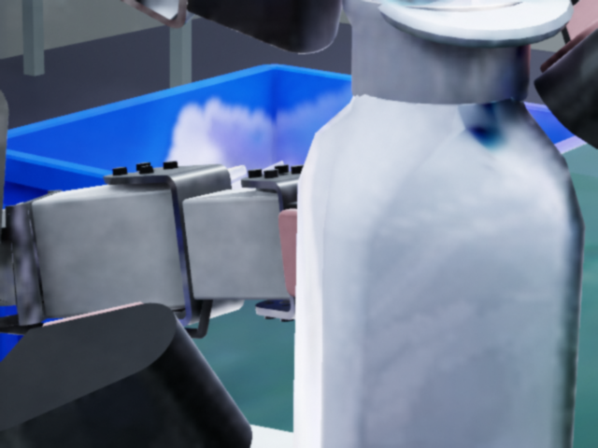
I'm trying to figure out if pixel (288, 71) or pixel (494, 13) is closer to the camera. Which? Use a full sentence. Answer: Between pixel (288, 71) and pixel (494, 13), the lens is nearest to pixel (494, 13).
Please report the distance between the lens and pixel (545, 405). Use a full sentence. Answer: The z-distance from the camera to pixel (545, 405) is 337 mm.
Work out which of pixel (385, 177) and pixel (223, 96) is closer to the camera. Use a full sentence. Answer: Comparing pixel (385, 177) with pixel (223, 96), the nearer to the camera is pixel (385, 177).
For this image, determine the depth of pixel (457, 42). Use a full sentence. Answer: Relative to the camera, pixel (457, 42) sits at a depth of 316 mm.
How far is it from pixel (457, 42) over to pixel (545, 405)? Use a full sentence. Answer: The vector from pixel (457, 42) to pixel (545, 405) has a length of 73 mm.
